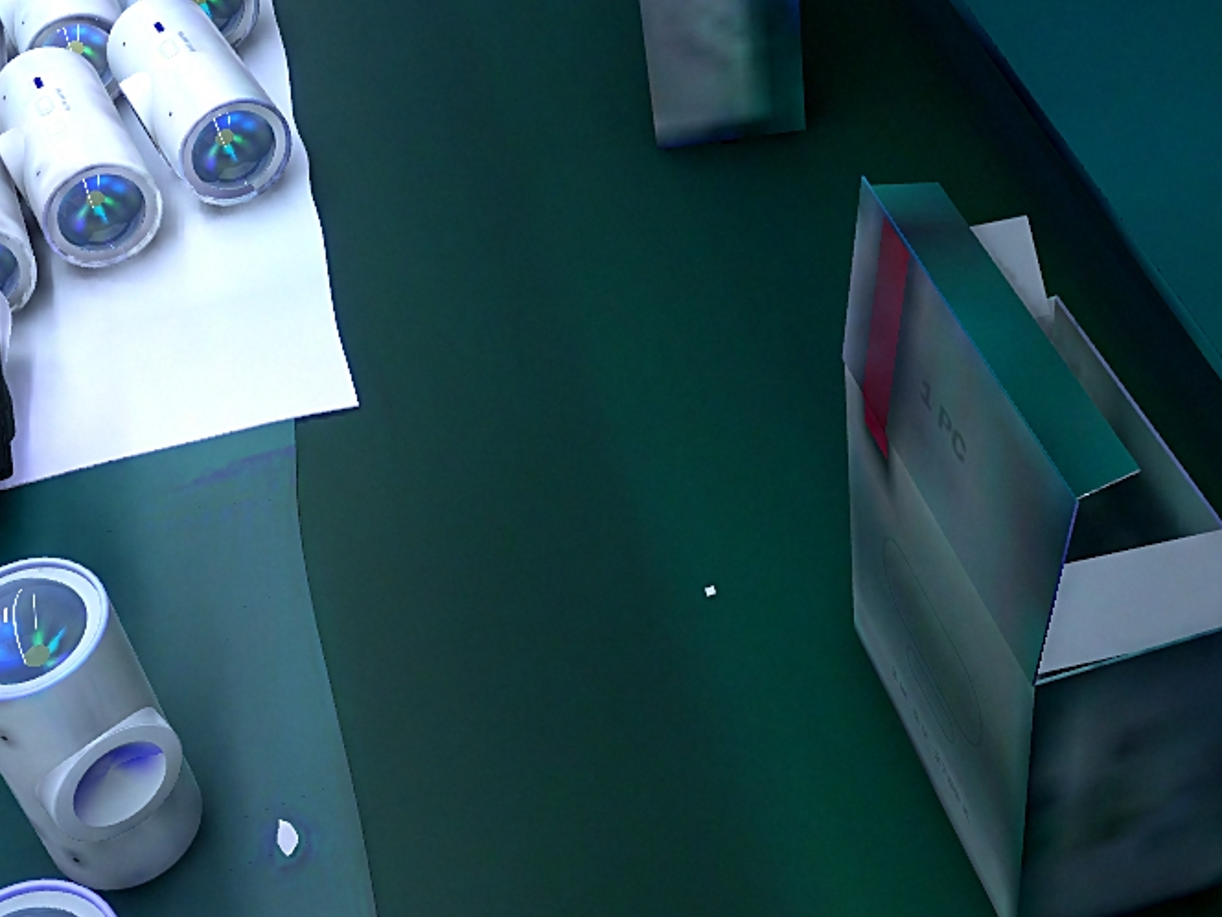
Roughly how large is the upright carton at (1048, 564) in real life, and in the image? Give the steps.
Physical size ≈ 20.2 cm
Edge pixels: (860, 188), (1211, 889)
Size in the image = sqrt((1211 - 860)^2 + (889 - 188)^2) = 784 px
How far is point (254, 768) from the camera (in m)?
0.578
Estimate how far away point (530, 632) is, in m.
0.596
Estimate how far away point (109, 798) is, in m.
0.529
